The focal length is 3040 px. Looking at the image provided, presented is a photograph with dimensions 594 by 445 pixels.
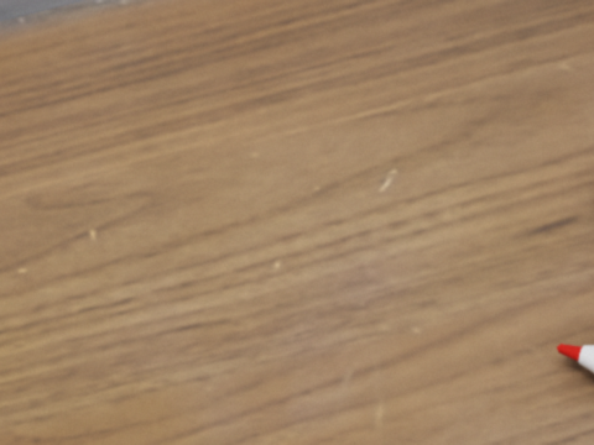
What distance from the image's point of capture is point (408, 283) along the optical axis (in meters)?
0.82

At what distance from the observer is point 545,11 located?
2.922ft

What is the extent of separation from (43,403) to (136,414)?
25 millimetres

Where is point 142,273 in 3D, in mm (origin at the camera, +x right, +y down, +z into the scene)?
(-42, 14, 831)

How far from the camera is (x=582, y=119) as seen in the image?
2.822ft

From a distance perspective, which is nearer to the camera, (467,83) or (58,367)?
(58,367)

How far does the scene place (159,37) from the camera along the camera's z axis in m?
0.89

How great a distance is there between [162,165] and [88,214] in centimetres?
2.7

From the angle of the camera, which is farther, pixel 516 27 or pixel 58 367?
pixel 516 27

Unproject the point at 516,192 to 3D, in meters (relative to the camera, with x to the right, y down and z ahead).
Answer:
(0.061, -0.008, 0.843)

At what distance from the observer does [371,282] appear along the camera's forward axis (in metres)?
0.82

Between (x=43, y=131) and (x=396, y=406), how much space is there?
0.14 m

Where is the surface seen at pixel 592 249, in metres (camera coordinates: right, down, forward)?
(0.080, 0.007, 0.827)

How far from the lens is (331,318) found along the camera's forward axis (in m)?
0.82

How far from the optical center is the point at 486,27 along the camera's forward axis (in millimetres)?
887

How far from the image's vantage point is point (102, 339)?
816mm

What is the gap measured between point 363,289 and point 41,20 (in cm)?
14.5

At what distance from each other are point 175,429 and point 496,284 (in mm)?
97

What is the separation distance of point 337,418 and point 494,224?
0.260ft

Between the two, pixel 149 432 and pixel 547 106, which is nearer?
pixel 149 432

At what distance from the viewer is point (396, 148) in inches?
33.73
